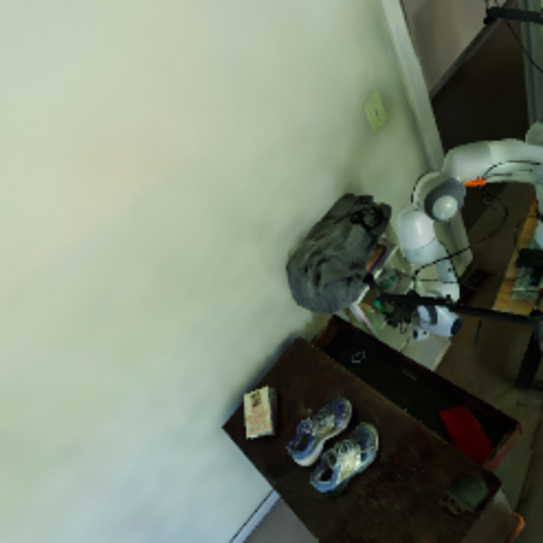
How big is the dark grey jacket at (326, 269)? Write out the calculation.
Real size ≈ 48.7 cm
Edge pixels: (306, 309), (363, 196)
Apparent size = √((363 - 306)² + (309 - 196)²) = 127 px
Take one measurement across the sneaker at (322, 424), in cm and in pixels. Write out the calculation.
Real size ≈ 26.7 cm
Edge pixels: (293, 459), (345, 398)
Apparent size = √((345 - 293)² + (459 - 398)²) = 80 px
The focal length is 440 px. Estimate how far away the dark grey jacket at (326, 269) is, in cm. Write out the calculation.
Depth = focal length × real size / apparent size = 440 × 48.7 / 127 = 168.7 cm
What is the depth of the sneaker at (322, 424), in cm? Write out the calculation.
Depth = focal length × real size / apparent size = 440 × 26.7 / 80 = 146.8 cm
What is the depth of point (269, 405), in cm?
165.1
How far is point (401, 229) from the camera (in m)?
1.361
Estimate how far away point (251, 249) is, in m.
1.565
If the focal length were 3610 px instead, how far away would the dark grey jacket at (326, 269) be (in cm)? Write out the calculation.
Depth = focal length × real size / apparent size = 3610 × 48.7 / 127 = 1384.3 cm
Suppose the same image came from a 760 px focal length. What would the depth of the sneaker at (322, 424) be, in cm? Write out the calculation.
Depth = focal length × real size / apparent size = 760 × 26.7 / 80 = 253.7 cm
